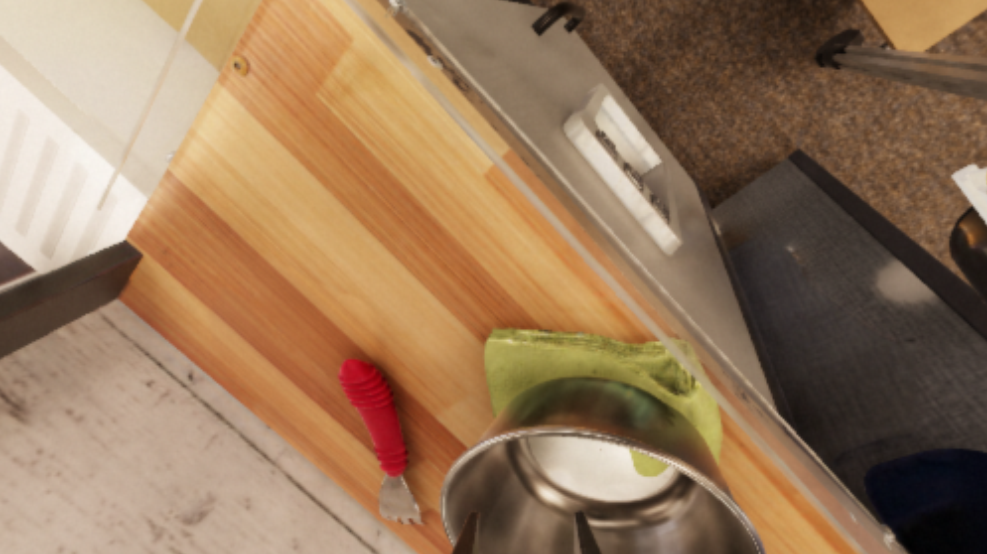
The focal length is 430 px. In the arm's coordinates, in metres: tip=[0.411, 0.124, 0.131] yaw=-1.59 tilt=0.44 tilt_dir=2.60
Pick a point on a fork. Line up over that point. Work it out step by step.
Fork: pixel (384, 423)
Where the gripper would land: (557, 389)
Offset right in the image ≈ -0.091 m
Offset up in the image ≈ -0.047 m
Image right, in the arm's axes = (cos(yaw), sin(yaw)) = (cos(-1.59), sin(-1.59)) = (-0.019, -1.000)
Image up, in the arm's axes = (-sin(yaw), cos(yaw)) = (1.000, -0.019)
Move = offset right · image right + offset up · image up = -0.091 · (-0.019, -1.000) + (-0.047) · (1.000, -0.019) = (-0.045, 0.092) m
New position = tip + move = (0.411, 0.124) + (-0.045, 0.092) = (0.366, 0.216) m
Length of the move = √((-0.045)² + 0.092²) = 0.102 m
Already lined up (within 0.02 m)? 0.102 ≥ 0.02, so no
